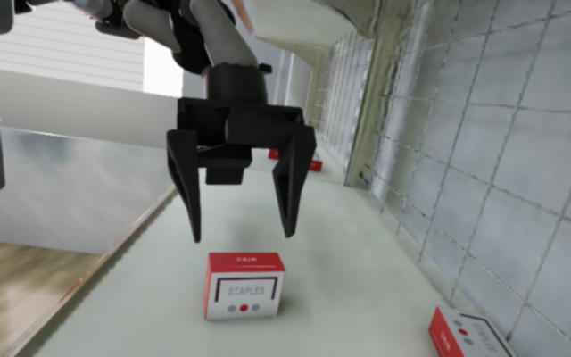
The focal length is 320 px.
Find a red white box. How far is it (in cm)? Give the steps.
Position in the image: (255, 295)
Edges: (204, 286), (282, 286)
Size in the image = 282 - 204 = 78 px
Actual size ≈ 5.6 cm
Depth = focal length · actual size / size in the image = 320 · 5.6 / 78 = 23.0 cm
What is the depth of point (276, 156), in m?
0.73
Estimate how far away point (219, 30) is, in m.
0.27
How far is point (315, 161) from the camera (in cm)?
68.0
